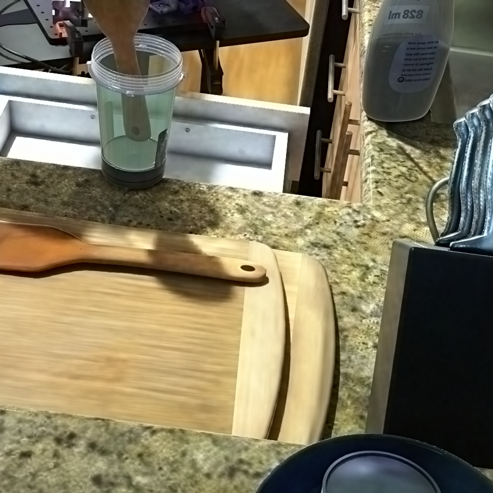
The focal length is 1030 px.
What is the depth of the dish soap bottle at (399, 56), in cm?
138.6
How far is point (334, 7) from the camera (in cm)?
230.6
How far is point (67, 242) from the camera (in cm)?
103.8
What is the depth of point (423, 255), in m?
0.818
